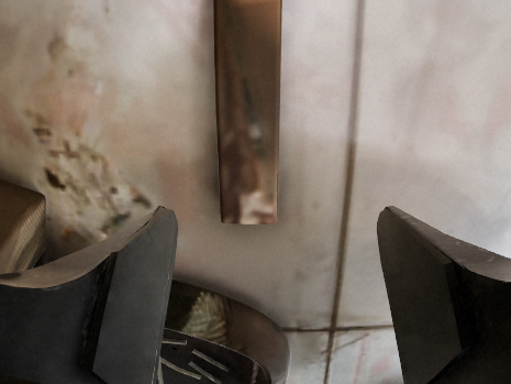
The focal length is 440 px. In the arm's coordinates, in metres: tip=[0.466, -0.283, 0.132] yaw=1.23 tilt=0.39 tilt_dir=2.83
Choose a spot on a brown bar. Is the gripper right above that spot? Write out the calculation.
Brown bar: pixel (252, 65)
Spot straight below the gripper: (275, 103)
Offset right in the image ≈ -0.012 m
Offset up in the image ≈ 0.021 m
Image right, in the arm's axes = (cos(yaw), sin(yaw)) = (cos(1.23), sin(1.23)) = (0.334, 0.942)
Image up, in the arm's axes = (-sin(yaw), cos(yaw)) = (-0.942, 0.334)
Move = offset right · image right + offset up · image up = -0.012 · (0.334, 0.942) + 0.021 · (-0.942, 0.334) = (-0.024, -0.004) m
Goal = tip + move = (0.466, -0.283) + (-0.024, -0.004) = (0.442, -0.287) m
Length of the move = √((-0.024)² + (-0.004)²) = 0.024 m
Lined up (within 0.02 m)? 0.024 ≥ 0.02, so no
